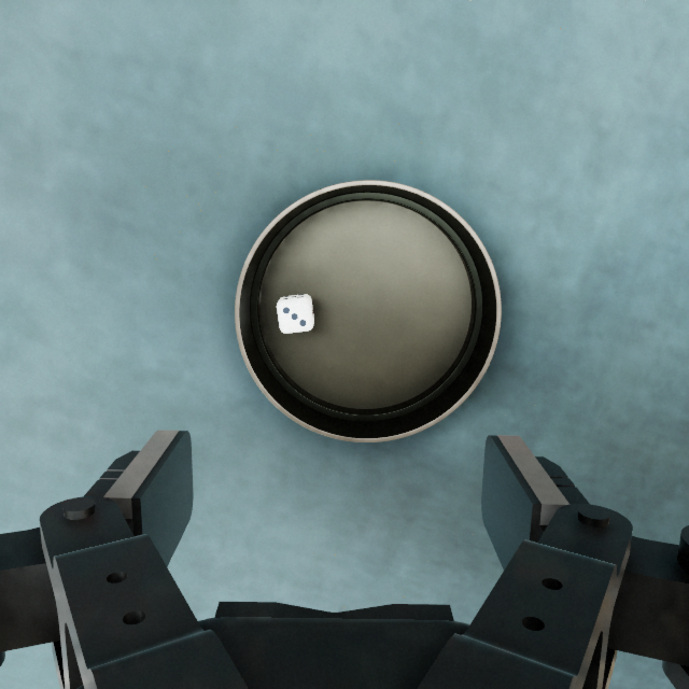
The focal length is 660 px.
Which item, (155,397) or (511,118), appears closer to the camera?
(511,118)

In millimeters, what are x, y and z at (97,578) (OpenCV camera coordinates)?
(-30, 29, 81)

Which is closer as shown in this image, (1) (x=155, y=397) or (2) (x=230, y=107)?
(2) (x=230, y=107)

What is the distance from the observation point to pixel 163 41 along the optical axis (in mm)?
203

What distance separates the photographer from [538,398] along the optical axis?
230 mm

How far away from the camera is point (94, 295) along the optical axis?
0.724 ft

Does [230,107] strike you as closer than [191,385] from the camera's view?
Yes

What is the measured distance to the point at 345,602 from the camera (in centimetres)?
24.7

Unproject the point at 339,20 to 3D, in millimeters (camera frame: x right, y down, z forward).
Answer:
(-1, -99, 202)

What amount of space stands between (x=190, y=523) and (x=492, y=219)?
0.497ft

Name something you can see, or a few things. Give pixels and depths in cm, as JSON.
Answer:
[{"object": "white die", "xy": [297, 312], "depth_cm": 20.7}]

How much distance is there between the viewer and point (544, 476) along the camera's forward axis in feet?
0.416

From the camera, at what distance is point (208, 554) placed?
0.243 meters

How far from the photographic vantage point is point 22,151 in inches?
8.27

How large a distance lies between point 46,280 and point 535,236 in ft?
0.535

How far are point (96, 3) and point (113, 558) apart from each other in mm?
181

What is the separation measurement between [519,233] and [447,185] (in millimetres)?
29

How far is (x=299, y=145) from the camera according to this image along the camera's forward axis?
0.210 metres
